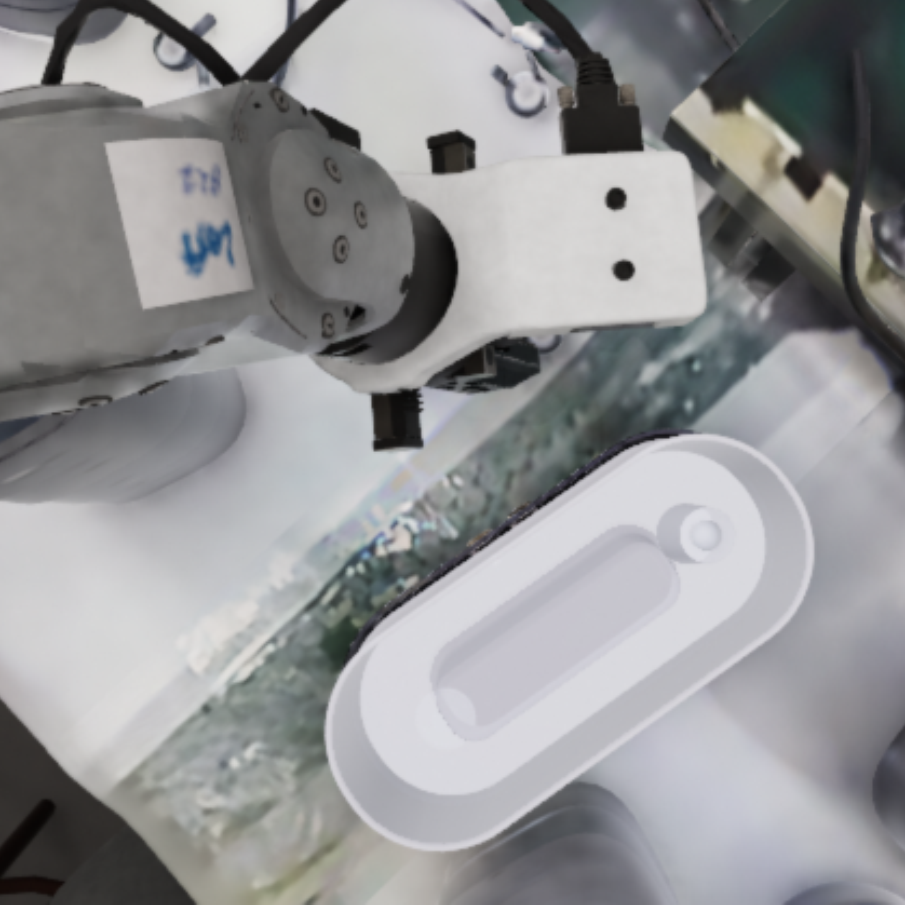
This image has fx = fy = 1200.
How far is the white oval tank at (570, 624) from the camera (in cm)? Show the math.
Actual size ≈ 17.4 cm
Edge pixels: (341, 790), (781, 473)
Size in the image = √((781 − 341)² + (790 − 473)²) = 542 px
Depth = focal length × actual size / size in the image = 1200 × 17.4 / 542 = 38.5 cm
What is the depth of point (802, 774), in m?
0.464
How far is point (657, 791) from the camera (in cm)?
46.3
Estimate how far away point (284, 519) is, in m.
0.474
